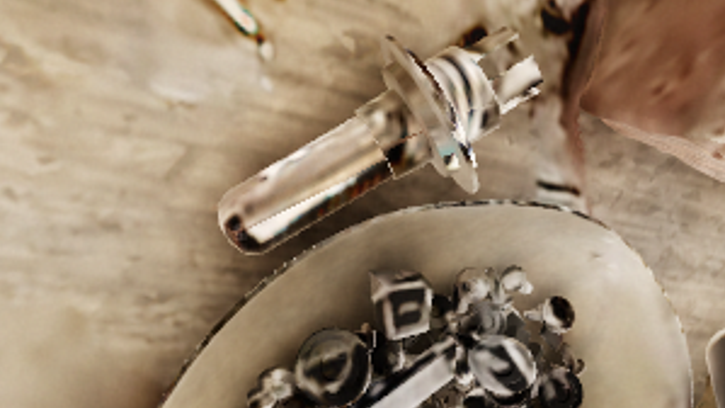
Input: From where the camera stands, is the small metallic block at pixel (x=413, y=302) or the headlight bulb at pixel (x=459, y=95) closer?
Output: The headlight bulb, I think.
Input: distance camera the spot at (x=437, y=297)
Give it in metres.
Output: The depth is 0.191 metres.
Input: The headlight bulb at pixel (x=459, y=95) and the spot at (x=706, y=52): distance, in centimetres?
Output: Straight line: 6.1 centimetres.
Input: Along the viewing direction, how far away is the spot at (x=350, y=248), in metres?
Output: The depth is 0.163 metres.
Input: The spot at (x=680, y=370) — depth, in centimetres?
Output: It's 22.4 centimetres away.
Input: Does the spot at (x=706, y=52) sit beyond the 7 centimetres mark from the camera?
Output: yes
